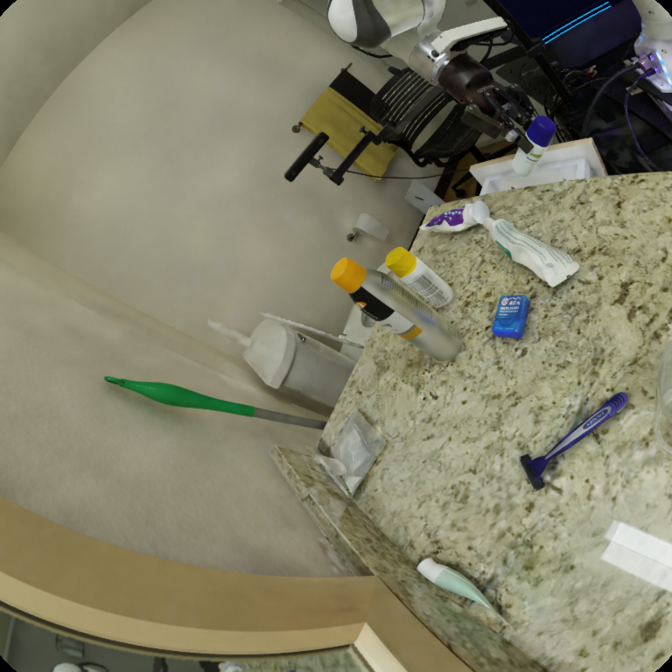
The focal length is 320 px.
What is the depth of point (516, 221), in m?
0.398
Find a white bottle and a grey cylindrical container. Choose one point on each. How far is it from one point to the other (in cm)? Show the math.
White bottle: at (433, 283), depth: about 42.3 cm
Grey cylindrical container: at (375, 302), depth: about 33.3 cm
Gap in the image plane: about 10.0 cm
Depth gap = 42.3 - 33.3 = 9.0 cm
Distance = sqrt(gap in the image plane^2 + depth gap^2) = sqrt(10.0^2 + 9.0^2) = 13.5 cm
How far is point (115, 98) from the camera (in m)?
1.033
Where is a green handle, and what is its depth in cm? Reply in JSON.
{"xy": [187, 395], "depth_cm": 44.6}
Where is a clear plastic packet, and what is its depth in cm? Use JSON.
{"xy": [363, 443], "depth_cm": 45.6}
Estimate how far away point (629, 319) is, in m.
0.221
